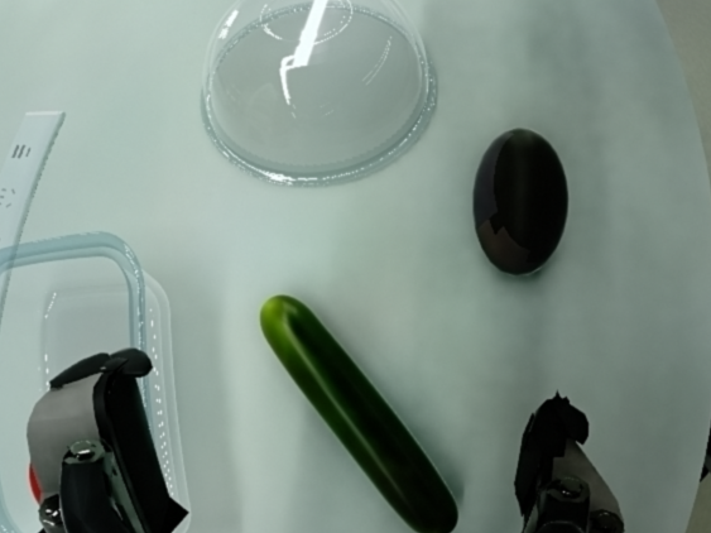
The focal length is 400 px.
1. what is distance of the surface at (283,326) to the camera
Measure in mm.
Approximately 194 mm
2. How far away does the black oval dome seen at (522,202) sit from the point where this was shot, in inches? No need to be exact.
Approximately 8 in
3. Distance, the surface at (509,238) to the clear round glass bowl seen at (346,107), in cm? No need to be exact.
Approximately 11 cm
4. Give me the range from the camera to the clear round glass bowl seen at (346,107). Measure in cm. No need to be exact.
Approximately 20 cm
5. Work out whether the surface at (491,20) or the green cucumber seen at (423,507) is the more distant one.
The surface at (491,20)
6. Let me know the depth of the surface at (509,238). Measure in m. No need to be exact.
Approximately 0.21 m
